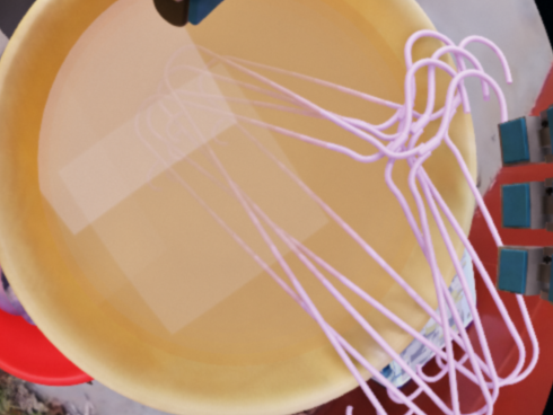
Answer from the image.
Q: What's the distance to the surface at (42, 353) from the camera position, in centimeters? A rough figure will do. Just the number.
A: 48
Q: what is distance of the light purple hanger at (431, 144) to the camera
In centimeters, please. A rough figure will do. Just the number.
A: 25
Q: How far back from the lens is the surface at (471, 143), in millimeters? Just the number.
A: 292
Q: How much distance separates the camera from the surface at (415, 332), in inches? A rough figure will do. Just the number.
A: 11
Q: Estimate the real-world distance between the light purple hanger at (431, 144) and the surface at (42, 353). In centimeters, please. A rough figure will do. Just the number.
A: 63
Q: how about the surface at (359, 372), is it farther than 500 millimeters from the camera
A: nope
